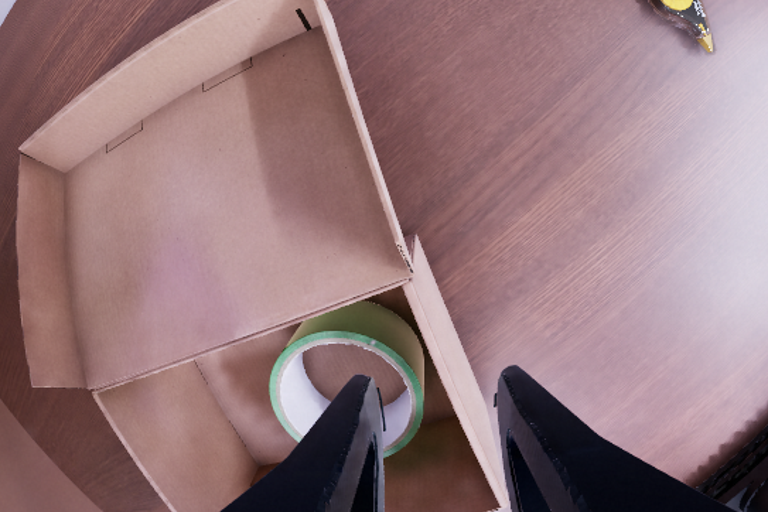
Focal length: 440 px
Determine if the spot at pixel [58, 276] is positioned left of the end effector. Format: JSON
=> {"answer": true}
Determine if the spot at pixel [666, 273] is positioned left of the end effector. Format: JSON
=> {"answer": false}
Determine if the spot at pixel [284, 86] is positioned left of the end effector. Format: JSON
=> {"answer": true}
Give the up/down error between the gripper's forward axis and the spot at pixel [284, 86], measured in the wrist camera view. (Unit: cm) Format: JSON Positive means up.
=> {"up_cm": 5.2}
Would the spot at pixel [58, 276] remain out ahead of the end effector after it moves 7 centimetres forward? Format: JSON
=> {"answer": true}
